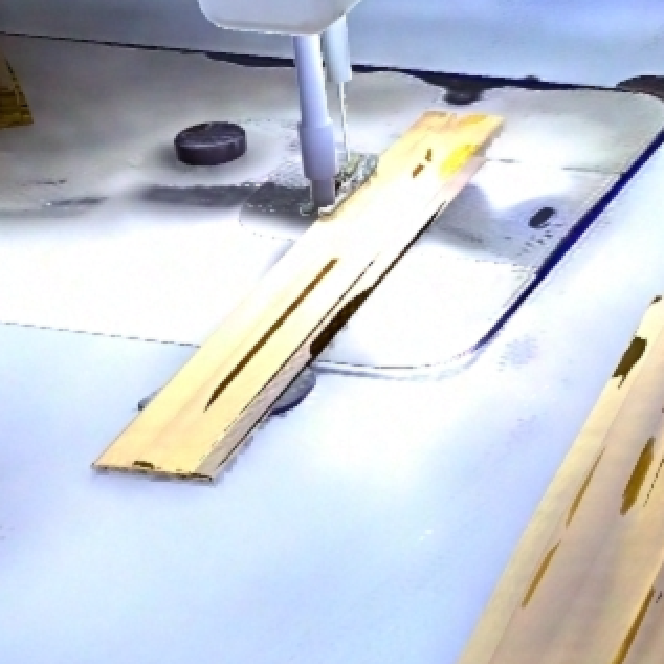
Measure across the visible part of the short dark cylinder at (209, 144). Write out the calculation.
Actual size ≈ 2.0 cm
Endpoints: (176, 149), (246, 139)
Apparent size = √((246 − 176)² + (149 − 139)²) = 71 px
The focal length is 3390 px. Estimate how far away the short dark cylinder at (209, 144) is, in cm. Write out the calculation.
Distance = focal length × actual size / apparent size = 3390 × 2.0 / 71 = 95.5 cm
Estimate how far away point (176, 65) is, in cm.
103.7
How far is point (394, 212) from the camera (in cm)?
93.0
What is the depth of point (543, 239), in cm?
91.7
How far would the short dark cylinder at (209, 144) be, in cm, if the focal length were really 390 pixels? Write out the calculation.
Distance = focal length × actual size / apparent size = 390 × 2.0 / 71 = 11.0 cm
